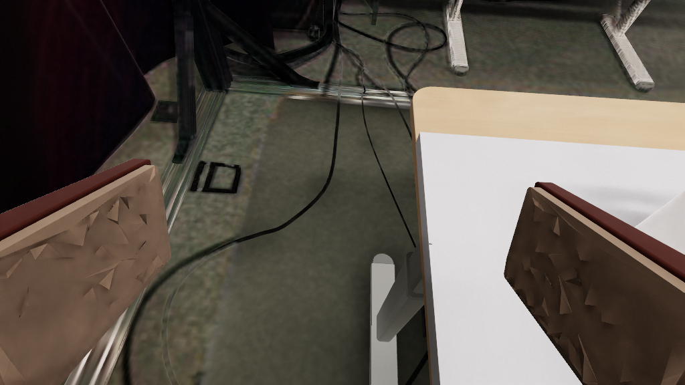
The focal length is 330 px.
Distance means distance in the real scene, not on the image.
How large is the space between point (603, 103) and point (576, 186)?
17.0 cm

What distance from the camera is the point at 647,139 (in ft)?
1.231

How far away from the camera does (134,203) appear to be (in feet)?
0.199

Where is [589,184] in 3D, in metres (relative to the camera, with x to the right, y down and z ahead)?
(0.231, -0.008, 0.313)

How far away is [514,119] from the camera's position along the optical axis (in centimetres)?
38.5

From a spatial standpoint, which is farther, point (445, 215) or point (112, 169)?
point (445, 215)

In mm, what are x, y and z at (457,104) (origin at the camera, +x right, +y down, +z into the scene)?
(136, -104, 395)

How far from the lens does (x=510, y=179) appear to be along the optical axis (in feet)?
1.024

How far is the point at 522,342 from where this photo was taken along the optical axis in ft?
0.770

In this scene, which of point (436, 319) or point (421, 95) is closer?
point (436, 319)

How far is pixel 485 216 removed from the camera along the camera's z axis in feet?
0.949

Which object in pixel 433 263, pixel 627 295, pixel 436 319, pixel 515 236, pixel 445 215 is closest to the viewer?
pixel 627 295

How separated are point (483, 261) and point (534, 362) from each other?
74 millimetres

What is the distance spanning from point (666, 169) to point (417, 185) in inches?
9.48

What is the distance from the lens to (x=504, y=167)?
12.59 inches

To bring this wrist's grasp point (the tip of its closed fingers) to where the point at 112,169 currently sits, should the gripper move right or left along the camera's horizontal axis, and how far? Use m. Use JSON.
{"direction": "left", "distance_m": 0.042}

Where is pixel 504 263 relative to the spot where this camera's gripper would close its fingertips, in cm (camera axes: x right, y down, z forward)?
(13.0, 5.0, 19.4)

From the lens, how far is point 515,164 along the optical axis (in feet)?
1.057

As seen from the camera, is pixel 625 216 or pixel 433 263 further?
pixel 625 216

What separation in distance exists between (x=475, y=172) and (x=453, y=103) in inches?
4.65

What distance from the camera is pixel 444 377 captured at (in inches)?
8.70

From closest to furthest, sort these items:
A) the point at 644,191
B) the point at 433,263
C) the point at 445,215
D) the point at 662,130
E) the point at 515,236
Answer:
1. the point at 515,236
2. the point at 433,263
3. the point at 445,215
4. the point at 644,191
5. the point at 662,130

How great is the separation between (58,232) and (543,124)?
43.9cm

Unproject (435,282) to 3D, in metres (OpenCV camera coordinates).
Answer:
(0.071, 0.069, 0.256)

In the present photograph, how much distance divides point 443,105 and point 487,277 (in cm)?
21.5

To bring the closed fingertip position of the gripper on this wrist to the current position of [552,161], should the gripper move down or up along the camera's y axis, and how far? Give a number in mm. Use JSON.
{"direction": "up", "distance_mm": 37}

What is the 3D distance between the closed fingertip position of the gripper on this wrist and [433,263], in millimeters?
211
